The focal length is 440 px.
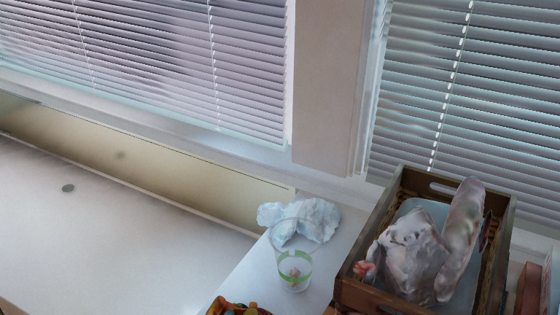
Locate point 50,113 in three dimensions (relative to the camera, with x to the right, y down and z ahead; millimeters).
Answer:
(-717, -138, 1376)

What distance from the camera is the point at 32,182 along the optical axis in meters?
1.361

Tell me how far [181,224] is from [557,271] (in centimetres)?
88.4

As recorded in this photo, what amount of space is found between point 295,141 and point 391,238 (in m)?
0.433

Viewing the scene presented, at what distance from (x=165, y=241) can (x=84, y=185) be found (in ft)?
1.239

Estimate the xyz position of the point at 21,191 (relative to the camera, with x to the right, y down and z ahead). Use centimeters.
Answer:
(-77.9, 10.2, 132.6)

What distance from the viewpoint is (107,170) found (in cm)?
137.9

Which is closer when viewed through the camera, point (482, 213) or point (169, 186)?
point (482, 213)

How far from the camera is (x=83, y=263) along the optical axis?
109.6 centimetres

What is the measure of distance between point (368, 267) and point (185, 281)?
62.1cm

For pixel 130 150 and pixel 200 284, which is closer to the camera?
pixel 200 284

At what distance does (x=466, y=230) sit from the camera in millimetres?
559

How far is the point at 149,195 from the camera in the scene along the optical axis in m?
1.317

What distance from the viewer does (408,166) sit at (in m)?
0.775

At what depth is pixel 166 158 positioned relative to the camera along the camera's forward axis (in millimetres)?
1206

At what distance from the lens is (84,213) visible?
1.249 metres
